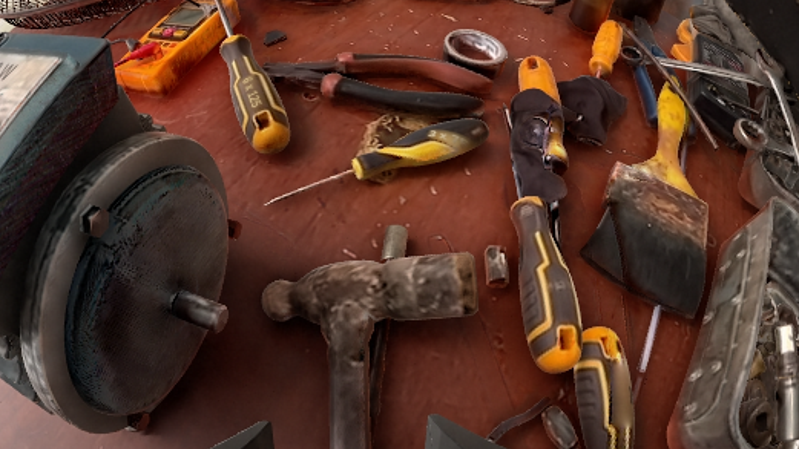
What's the offset between my fingertips and the hammer at column 422, row 284, per axis of my own frame?
right 2.9 cm, up 2.3 cm, forward 7.2 cm
What's the offset between my fingertips and the paint brush at column 634, row 229, per axis of my own frame?
right 15.8 cm, up 4.3 cm, forward 11.6 cm
What's the offset between my fingertips and the point at column 261, row 161, per axis of my own frame?
left 5.3 cm, up 7.2 cm, forward 16.1 cm
What's the offset between my fingertips and the point at column 581, row 222, per axis of my own frame?
right 13.3 cm, up 4.2 cm, forward 13.5 cm
In a straight line, how far is the point at column 601, row 360 from the fingertips?
12.6 cm
